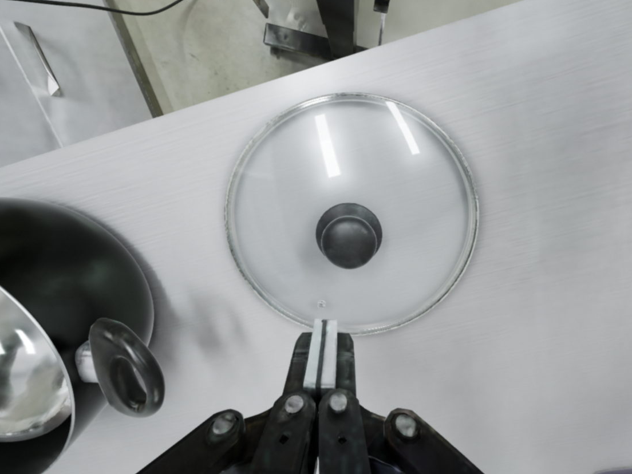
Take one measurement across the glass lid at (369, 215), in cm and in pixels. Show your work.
Physical size ≈ 24.3 cm
Endpoints: (225, 194), (477, 231)
Apparent size = √((477 - 225)² + (231 - 194)²) = 255 px
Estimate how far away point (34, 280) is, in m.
0.193
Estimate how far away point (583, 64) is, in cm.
23.1
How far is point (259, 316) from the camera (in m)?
0.300
